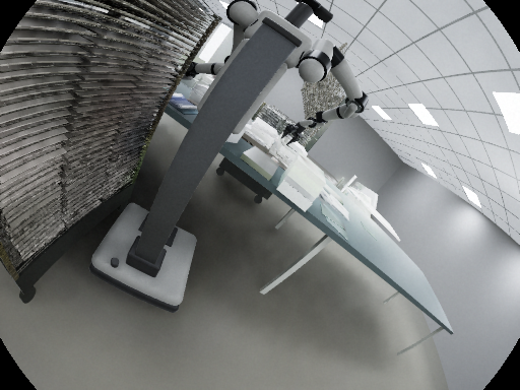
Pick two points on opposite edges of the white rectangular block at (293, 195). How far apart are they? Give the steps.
True size: about 20.2 cm
Opposite edges: (281, 177), (305, 211)
Apparent size = sqrt((305 - 281)^2 + (211 - 177)^2) = 42 px
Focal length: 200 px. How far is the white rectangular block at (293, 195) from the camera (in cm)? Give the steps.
Distance = focal length * true size / apparent size = 200 * 20.2 / 42 = 96.2 cm
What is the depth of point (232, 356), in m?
0.87
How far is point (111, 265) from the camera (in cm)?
68.0
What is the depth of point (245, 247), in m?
1.68
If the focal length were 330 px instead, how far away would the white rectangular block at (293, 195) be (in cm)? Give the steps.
Distance = focal length * true size / apparent size = 330 * 20.2 / 42 = 158.7 cm
